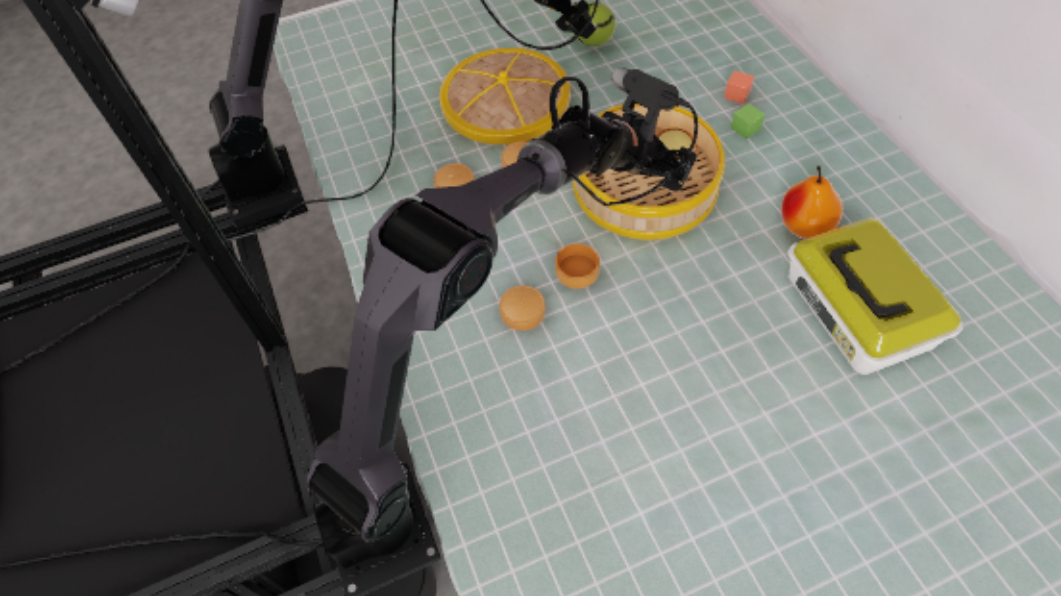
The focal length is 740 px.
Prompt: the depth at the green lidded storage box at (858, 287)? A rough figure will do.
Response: Roughly 91 centimetres.

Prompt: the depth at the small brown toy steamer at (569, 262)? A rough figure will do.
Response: Roughly 105 centimetres.

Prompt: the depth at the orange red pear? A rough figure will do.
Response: Roughly 100 centimetres.

